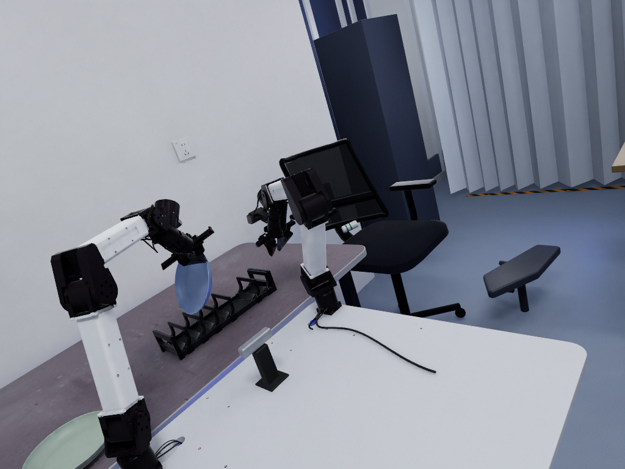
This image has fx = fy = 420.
For this image, determine the depth of the blue plate near (x=188, y=295). I need it in meters. No need to be exact.
1.3
If I'm looking through this camera, how far away is the black plate rack near (x=176, y=345), in meters? No need to be exact.
1.2
How far into the scene is the spot at pixel (x=184, y=38), counting from the camera, in meters? No need to be exact.
1.9
Distance of the spot at pixel (x=276, y=163) from the lens, in meters? No need to be exact.
2.3
